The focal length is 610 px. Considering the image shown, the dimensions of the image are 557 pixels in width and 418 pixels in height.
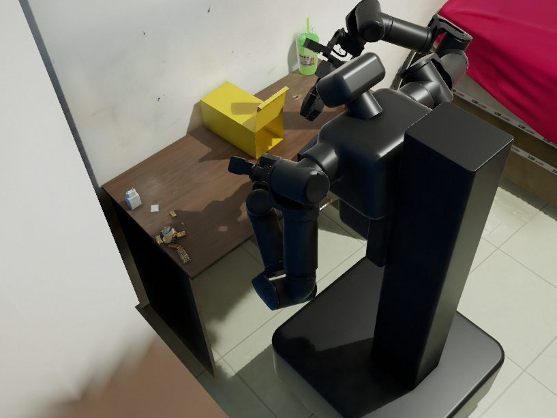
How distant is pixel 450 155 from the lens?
4.188 feet

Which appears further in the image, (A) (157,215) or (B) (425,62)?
(A) (157,215)

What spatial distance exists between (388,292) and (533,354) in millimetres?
1005

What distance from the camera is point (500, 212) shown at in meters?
2.90

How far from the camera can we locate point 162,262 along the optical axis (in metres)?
2.01

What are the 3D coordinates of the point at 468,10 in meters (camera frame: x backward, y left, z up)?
(-2.754, -0.836, 0.876)

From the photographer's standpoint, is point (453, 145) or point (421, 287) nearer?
point (453, 145)

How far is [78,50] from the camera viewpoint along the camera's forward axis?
1.72m

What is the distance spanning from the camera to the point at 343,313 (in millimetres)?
2209

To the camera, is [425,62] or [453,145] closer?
[453,145]

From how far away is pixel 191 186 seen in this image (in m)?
2.03

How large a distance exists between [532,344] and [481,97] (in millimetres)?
1099

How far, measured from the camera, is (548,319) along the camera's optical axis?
8.273 feet

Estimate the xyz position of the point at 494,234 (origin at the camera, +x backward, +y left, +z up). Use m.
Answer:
(-2.814, -0.975, -0.114)

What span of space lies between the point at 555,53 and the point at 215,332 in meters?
1.79

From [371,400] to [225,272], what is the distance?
3.198ft

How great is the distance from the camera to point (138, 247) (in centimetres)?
218.6
